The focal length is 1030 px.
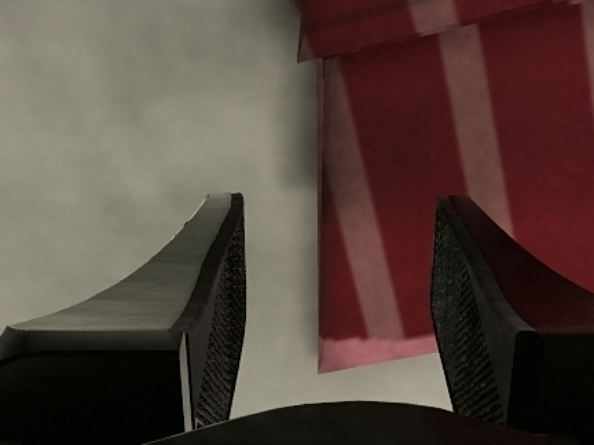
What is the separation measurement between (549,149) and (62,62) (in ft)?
0.316

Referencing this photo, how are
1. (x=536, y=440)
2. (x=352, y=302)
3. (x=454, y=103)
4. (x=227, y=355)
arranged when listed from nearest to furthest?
(x=536, y=440) < (x=227, y=355) < (x=454, y=103) < (x=352, y=302)

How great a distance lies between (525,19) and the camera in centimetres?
18.5

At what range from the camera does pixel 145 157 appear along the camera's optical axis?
0.691ft

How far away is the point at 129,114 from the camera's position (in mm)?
206

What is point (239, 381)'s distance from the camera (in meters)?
0.237

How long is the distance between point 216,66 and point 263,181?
0.027 metres

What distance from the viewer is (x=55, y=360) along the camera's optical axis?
4.46 inches

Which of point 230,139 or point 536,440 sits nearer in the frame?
point 536,440

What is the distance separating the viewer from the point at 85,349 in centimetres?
11.3

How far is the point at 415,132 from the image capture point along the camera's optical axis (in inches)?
7.71

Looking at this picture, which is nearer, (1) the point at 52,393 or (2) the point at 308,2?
(1) the point at 52,393

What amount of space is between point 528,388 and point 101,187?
0.394ft

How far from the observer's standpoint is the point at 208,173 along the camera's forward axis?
21.2 centimetres

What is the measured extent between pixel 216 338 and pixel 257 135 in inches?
2.53

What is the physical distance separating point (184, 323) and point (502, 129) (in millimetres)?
94

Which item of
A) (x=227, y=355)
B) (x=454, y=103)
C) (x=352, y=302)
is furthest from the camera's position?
(x=352, y=302)

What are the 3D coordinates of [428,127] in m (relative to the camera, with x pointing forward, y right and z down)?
(0.195, 0.025, -0.018)

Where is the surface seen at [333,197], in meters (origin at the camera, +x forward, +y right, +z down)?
(0.203, 0.007, -0.005)

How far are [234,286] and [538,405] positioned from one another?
0.217ft

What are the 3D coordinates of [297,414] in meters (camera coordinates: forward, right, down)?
(0.097, 0.000, 0.018)

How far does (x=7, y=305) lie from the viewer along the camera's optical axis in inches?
9.01

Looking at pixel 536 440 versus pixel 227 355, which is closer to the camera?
pixel 536 440
